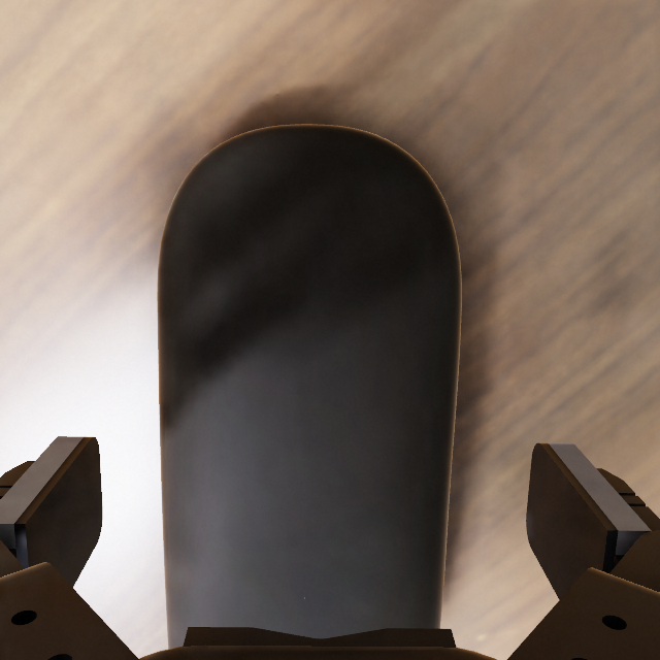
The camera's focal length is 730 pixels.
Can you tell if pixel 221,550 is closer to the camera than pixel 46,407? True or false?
True
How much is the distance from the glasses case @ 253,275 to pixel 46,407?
About 7.9 centimetres
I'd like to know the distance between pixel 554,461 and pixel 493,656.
About 11.1 centimetres
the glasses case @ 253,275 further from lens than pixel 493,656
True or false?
False
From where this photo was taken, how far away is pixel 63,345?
About 19.2 centimetres
